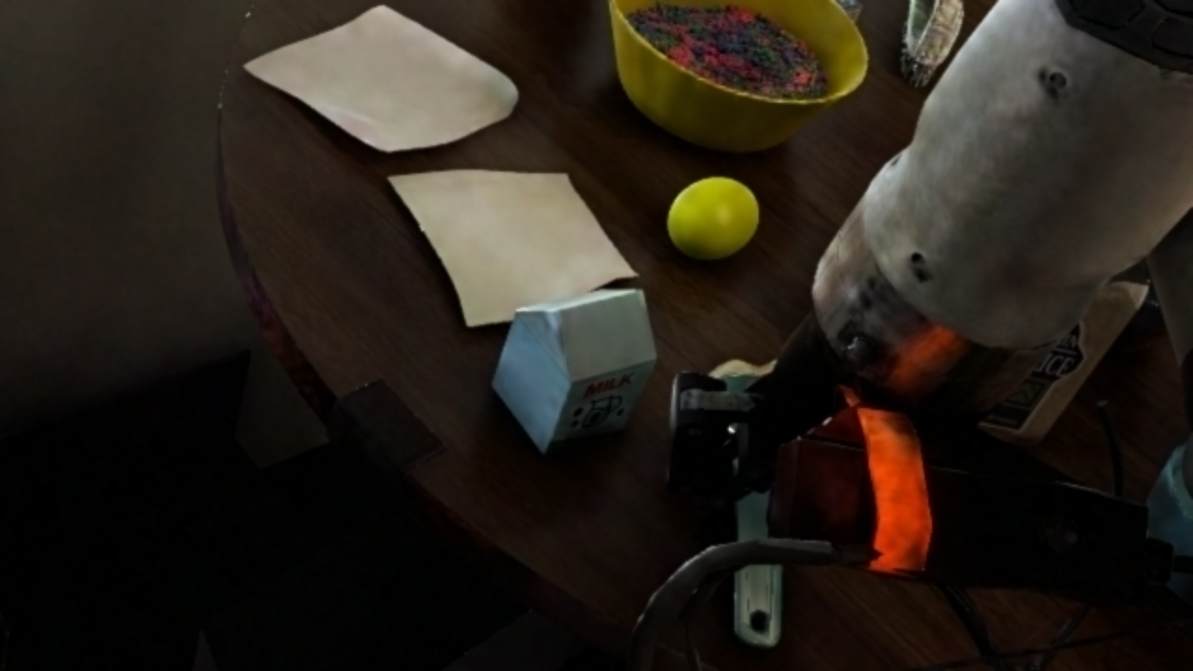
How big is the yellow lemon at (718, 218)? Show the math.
True size ≈ 5.2 cm
Edges: (669, 218), (758, 218)
Size in the image = 758 − 669 = 89 px
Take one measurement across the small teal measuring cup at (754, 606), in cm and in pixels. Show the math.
True size ≈ 2.2 cm
Edges: (734, 606), (781, 606)
Size in the image = 781 − 734 = 47 px
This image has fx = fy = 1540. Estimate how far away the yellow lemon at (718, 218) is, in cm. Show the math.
Distance = focal length × true size / size in the image = 1540 × 5.2 / 89 = 90.0 cm
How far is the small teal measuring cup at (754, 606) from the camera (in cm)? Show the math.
Distance = focal length × true size / size in the image = 1540 × 2.2 / 47 = 72.1 cm
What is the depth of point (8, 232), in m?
1.557
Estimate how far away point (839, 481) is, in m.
0.529
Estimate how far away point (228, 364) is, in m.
1.955
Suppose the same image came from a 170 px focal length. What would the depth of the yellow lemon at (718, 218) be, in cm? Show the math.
Distance = focal length × true size / size in the image = 170 × 5.2 / 89 = 9.9 cm
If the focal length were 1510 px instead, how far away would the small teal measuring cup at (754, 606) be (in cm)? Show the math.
Distance = focal length × true size / size in the image = 1510 × 2.2 / 47 = 70.7 cm
